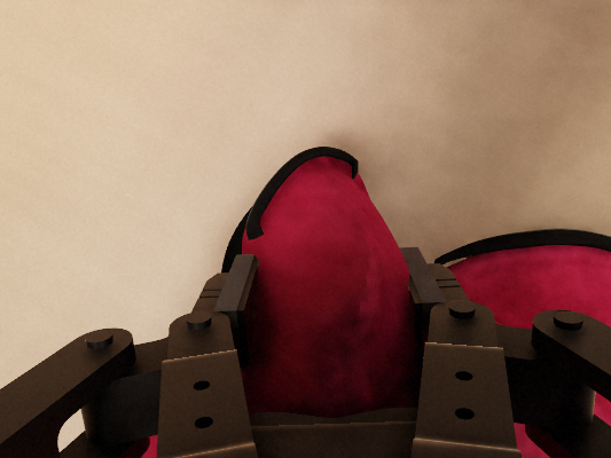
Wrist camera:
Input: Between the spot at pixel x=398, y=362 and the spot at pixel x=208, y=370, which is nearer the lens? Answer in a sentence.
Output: That would be the spot at pixel x=208, y=370.
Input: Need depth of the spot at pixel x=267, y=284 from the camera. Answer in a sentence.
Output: It's roughly 139 mm from the lens.
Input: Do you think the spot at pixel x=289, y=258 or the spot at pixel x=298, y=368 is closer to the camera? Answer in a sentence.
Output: The spot at pixel x=298, y=368 is closer.
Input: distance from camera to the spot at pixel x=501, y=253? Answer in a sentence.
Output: The depth is 192 mm.
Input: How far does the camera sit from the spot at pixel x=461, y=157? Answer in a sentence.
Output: It's 197 mm away.
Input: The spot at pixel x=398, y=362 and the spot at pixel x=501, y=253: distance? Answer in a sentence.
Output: It comes to 92 mm.
